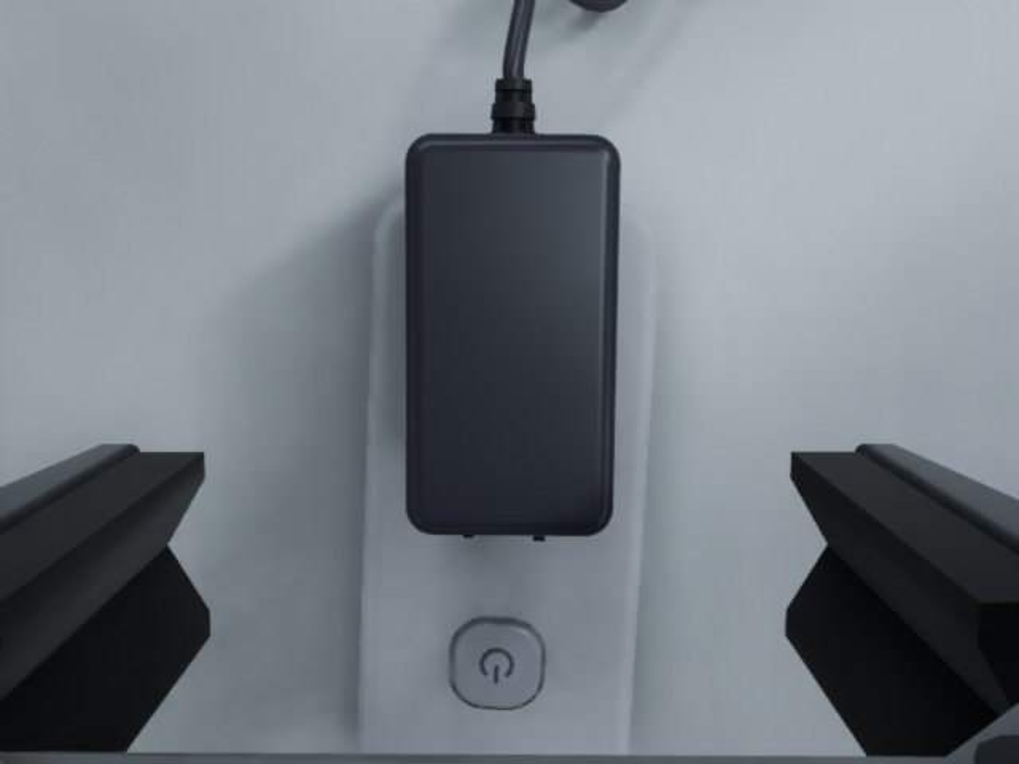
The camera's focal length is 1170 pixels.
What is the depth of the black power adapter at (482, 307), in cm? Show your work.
Physical size ≈ 2.9 cm
Edge pixels: (404, 307), (617, 307)
Apparent size = 617 - 404 = 213 px
Depth = focal length · physical size / apparent size = 1170 · 2.9 / 213 = 15.9 cm
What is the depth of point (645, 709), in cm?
24.7
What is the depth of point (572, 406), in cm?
16.0
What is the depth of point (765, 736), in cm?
24.8
